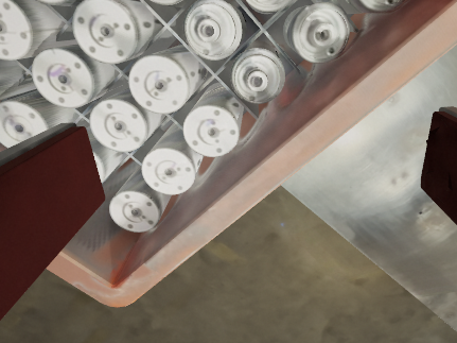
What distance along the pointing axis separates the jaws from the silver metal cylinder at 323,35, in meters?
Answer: 0.129 meters
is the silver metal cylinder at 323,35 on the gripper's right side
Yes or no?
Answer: yes
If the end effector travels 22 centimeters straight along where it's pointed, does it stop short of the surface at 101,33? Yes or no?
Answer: no
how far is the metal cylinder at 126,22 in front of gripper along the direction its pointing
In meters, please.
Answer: 0.124 meters
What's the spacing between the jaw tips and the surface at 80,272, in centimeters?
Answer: 19.8 centimeters
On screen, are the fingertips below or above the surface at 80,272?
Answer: above
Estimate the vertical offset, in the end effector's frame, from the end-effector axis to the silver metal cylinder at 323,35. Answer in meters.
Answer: 0.024 meters up
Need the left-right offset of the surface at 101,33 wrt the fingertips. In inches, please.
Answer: 3.8 inches left
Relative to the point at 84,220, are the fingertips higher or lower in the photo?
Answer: higher
